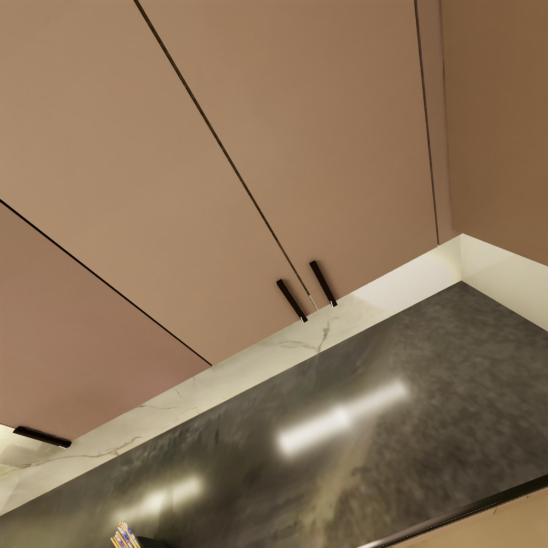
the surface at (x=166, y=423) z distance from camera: 1094 millimeters
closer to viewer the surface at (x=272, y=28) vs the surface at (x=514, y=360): the surface at (x=272, y=28)
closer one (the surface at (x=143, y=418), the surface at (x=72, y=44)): the surface at (x=72, y=44)
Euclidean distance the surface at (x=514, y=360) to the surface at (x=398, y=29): 931 millimeters
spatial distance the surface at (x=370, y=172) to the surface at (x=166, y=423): 1370 millimeters
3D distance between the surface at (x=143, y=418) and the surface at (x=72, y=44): 1306 millimeters
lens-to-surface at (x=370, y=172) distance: 322 millimeters
